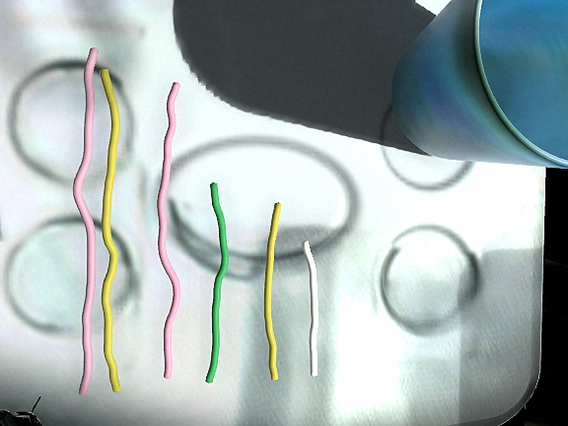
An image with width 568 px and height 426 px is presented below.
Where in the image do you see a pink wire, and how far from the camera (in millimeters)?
(89, 223), 215 millimeters

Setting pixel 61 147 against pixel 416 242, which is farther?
pixel 416 242

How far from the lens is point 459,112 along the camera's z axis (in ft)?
0.560

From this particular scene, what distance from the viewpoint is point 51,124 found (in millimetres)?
217

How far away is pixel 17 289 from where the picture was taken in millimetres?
216

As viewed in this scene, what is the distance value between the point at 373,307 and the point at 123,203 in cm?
11.0

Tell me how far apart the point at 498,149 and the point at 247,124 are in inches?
3.96

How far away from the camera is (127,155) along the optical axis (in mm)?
220

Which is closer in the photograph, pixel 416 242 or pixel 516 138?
pixel 516 138

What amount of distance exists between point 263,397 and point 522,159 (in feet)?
0.453

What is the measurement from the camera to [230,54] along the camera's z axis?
225mm

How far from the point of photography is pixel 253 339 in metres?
0.230

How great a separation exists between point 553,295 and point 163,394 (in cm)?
27.3

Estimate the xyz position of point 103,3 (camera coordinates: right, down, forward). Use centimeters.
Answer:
(-6.9, -8.0, 21.7)

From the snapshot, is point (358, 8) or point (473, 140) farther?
point (358, 8)

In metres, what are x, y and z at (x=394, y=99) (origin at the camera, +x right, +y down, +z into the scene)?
(0.045, -0.047, 0.228)

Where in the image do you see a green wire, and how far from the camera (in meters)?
[223, 231], 0.223 meters

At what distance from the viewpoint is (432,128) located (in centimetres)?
20.0

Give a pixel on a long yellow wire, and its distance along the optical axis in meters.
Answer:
[110, 274], 0.216 meters

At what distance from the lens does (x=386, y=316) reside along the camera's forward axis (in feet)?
0.783

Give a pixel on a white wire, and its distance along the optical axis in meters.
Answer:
[314,305], 0.230 meters
